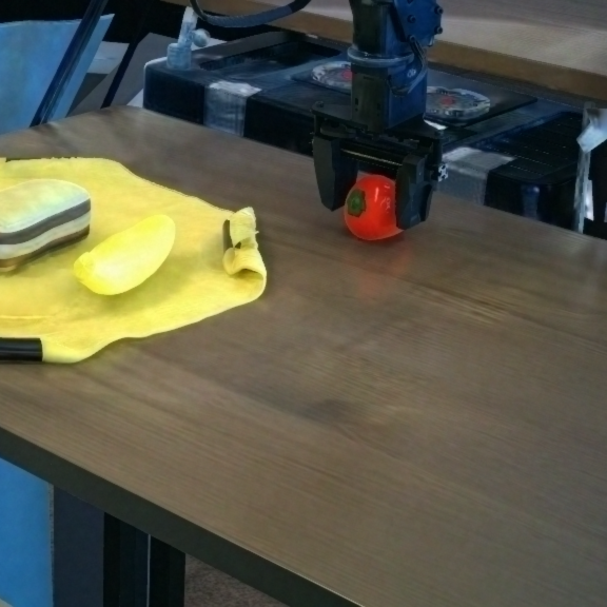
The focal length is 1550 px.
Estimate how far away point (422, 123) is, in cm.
95.5
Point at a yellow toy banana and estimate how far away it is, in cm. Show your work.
Location: (102, 271)
Opposite edges: (114, 234), (144, 280)
Span in pixels = sqrt((144 - 114)^2 + (280 - 234)^2) = 55 px
Real span: about 3.1 cm
Distance = focal length * real span / span in pixels = 1550 * 3.1 / 55 = 87.4 cm
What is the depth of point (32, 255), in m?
0.922
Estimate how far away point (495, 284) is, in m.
0.930
